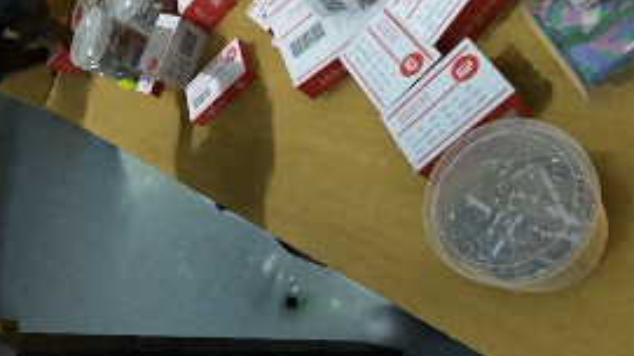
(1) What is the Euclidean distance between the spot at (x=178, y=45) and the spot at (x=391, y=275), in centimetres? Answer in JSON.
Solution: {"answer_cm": 27.6}
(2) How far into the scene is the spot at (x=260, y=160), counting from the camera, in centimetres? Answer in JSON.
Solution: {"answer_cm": 31.3}
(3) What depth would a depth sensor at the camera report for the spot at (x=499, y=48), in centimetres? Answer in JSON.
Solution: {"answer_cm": 22.1}
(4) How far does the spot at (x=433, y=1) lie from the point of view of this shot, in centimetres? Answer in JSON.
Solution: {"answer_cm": 21.5}
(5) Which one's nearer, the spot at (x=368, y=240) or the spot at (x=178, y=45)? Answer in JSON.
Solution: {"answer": "spot at (x=368, y=240)"}
